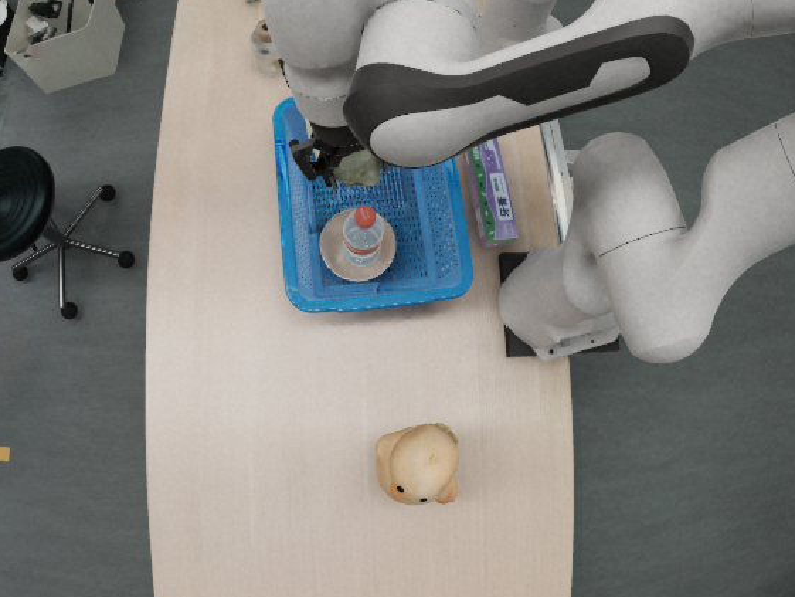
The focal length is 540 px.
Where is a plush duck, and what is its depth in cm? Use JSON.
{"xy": [411, 478], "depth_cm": 61.5}
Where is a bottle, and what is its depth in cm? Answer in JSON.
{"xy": [364, 254], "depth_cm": 78.5}
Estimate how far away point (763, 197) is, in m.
0.353
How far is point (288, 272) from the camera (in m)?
0.763
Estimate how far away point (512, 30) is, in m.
0.796
